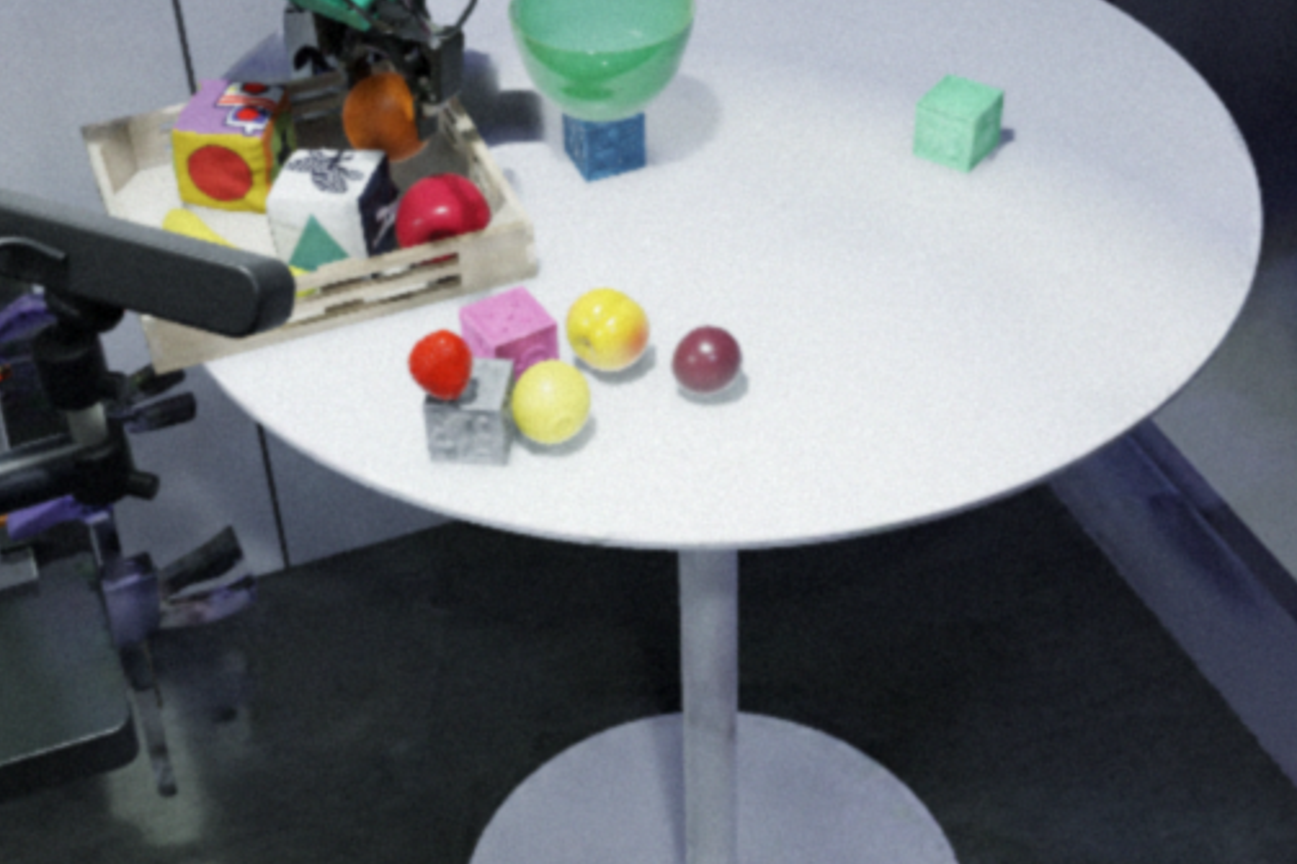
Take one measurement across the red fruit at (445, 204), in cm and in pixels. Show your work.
Real size ~ 6.7 cm
Edge pixels: (397, 216), (482, 195)
Apparent size = sqrt((482 - 397)**2 + (216 - 195)**2) = 88 px
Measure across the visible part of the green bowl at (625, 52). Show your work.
Real size ~ 13.6 cm
Edge pixels: (516, 42), (687, 42)
Apparent size = 687 - 516 = 171 px
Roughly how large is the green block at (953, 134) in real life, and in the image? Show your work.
Real size ~ 7.5 cm
Edge pixels: (944, 164), (970, 80)
Apparent size = sqrt((970 - 944)**2 + (164 - 80)**2) = 88 px
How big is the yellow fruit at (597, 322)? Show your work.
Real size ~ 6.4 cm
Edge pixels: (570, 304), (643, 353)
Apparent size = sqrt((643 - 570)**2 + (353 - 304)**2) = 88 px
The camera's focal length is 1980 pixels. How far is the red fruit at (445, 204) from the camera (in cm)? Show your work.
Depth = focal length * real size / apparent size = 1980 * 6.7 / 88 = 150.8 cm
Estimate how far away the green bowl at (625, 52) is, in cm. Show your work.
Depth = focal length * real size / apparent size = 1980 * 13.6 / 171 = 157.5 cm
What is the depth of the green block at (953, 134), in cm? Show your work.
Depth = focal length * real size / apparent size = 1980 * 7.5 / 88 = 168.8 cm
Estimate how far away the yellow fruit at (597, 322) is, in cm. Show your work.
Depth = focal length * real size / apparent size = 1980 * 6.4 / 88 = 144.0 cm
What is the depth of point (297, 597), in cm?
275.8
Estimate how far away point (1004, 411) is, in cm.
141.2
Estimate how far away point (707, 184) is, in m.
1.64
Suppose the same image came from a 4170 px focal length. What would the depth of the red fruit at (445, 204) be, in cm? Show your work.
Depth = focal length * real size / apparent size = 4170 * 6.7 / 88 = 317.5 cm
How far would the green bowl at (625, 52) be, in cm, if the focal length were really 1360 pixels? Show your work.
Depth = focal length * real size / apparent size = 1360 * 13.6 / 171 = 108.2 cm
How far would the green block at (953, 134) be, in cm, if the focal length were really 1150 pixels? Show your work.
Depth = focal length * real size / apparent size = 1150 * 7.5 / 88 = 98.0 cm
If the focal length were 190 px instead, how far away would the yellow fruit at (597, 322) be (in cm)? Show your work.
Depth = focal length * real size / apparent size = 190 * 6.4 / 88 = 13.8 cm
